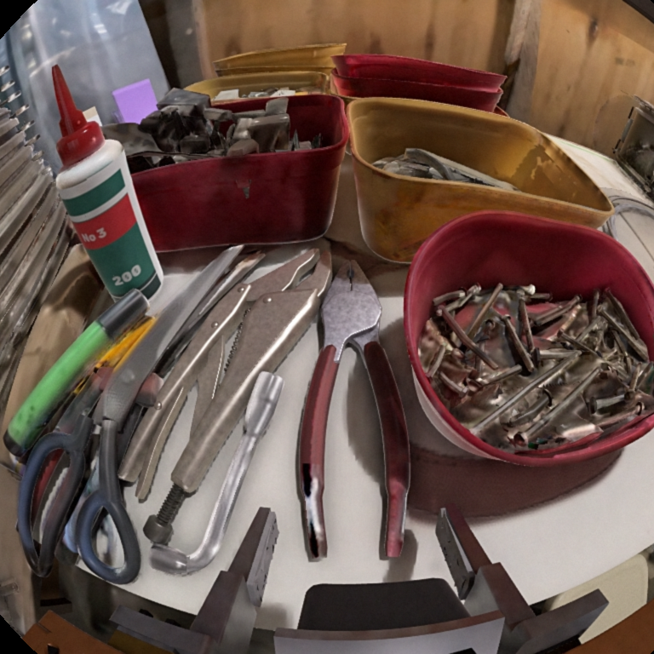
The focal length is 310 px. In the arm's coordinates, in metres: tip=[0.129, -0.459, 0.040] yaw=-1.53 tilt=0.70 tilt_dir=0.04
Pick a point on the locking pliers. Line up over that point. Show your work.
Locking pliers: at (280, 296)
Spot straight below the gripper: (355, 522)
Offset right in the picture ≈ -0.045 m
Offset up in the picture ≈ 0.128 m
Picture right, in the arm's axes = (cos(yaw), sin(yaw)) = (cos(-1.53), sin(-1.53)) = (0.041, -0.999)
Picture up, in the arm's axes = (-sin(yaw), cos(yaw)) = (0.999, 0.041)
Move = offset right × picture right + offset up × picture up = -0.045 × (0.041, -0.999) + 0.128 × (0.999, 0.041) = (0.126, 0.050) m
Target = tip + move = (0.129, -0.459) + (0.126, 0.050) = (0.255, -0.409) m
Distance to move = √(0.126² + 0.050²) = 0.136 m
Lined up before moving (within 0.02 m)? 0.136 ≥ 0.02, so no
